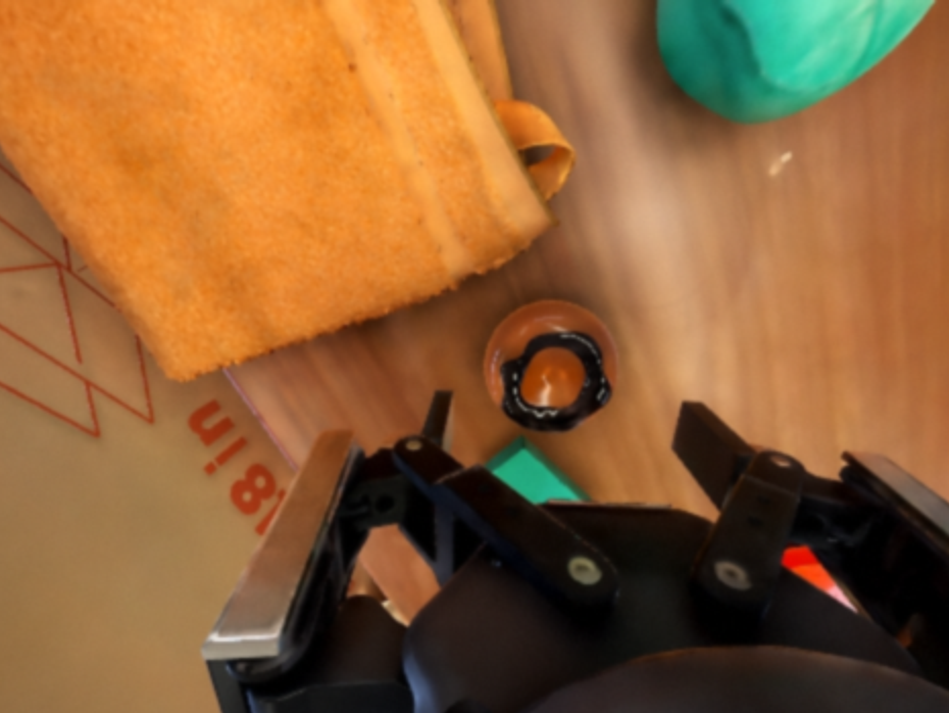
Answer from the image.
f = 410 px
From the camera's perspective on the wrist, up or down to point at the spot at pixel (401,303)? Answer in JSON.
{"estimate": "up"}

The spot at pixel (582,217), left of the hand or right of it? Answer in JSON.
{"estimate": "right"}

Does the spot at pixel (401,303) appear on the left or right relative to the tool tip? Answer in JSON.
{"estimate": "left"}

